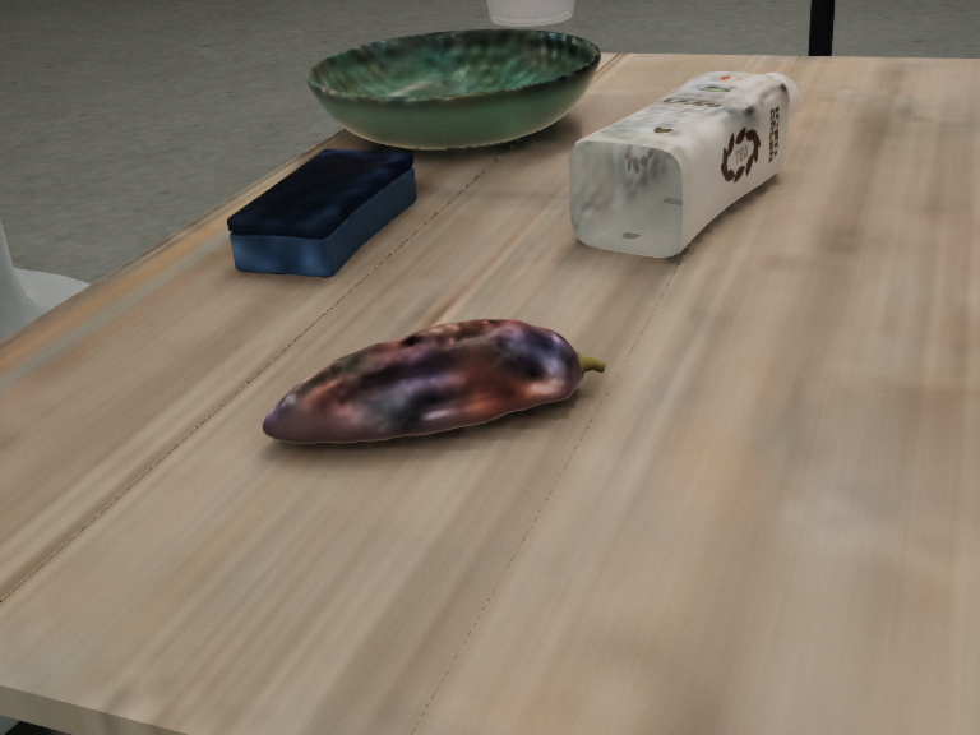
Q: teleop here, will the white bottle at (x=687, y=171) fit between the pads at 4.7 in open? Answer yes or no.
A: Yes
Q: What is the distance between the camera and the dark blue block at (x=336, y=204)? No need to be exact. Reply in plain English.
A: In camera coordinates, the dark blue block at (x=336, y=204) has a depth of 24 in.
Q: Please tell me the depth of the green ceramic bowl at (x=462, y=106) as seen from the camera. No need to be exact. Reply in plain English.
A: The green ceramic bowl at (x=462, y=106) appears at a camera distance of 29 in.
